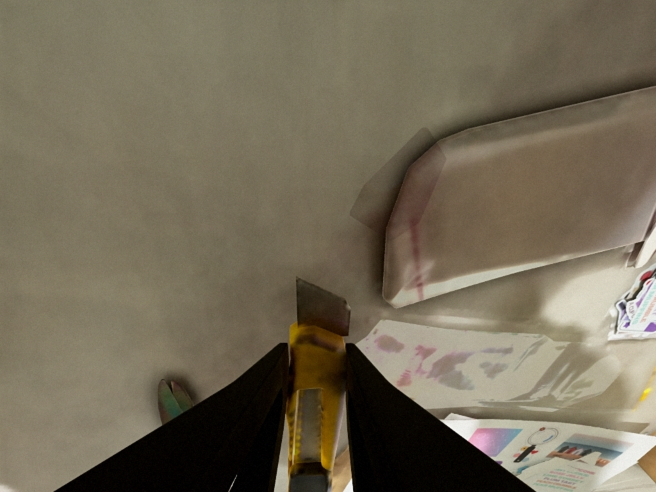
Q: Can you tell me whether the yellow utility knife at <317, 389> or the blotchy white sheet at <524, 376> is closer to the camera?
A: yellow utility knife
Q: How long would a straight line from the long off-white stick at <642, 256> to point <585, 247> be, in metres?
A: 0.034
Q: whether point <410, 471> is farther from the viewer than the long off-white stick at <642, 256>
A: no
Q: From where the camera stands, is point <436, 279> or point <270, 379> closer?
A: point <270, 379>
